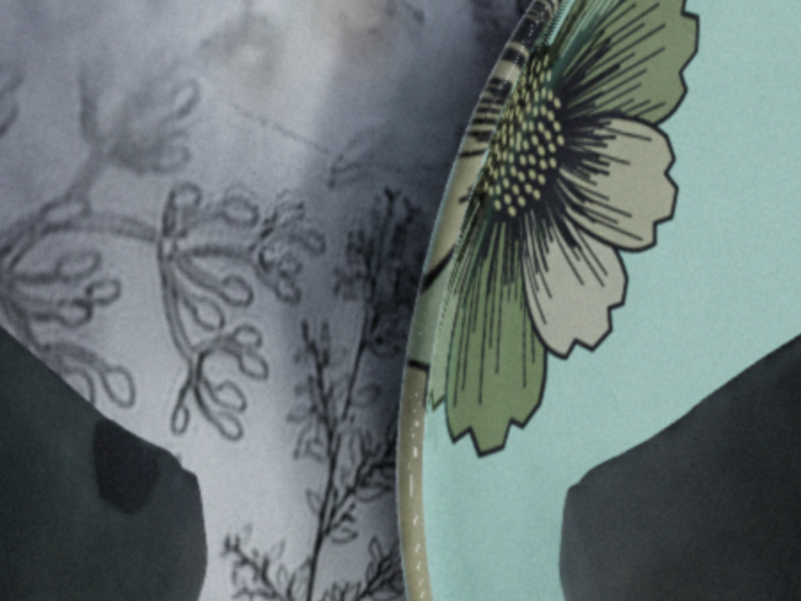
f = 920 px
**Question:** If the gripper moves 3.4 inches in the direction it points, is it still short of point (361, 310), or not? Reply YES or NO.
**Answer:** NO.

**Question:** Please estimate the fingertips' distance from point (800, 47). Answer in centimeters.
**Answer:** 13.3 centimeters.

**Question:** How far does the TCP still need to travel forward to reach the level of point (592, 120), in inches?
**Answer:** 2.7 inches.

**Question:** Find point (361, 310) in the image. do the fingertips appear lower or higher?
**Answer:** Lower.

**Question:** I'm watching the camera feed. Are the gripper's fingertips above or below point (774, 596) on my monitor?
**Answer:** Above.

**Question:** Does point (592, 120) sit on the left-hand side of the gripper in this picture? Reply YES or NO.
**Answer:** NO.

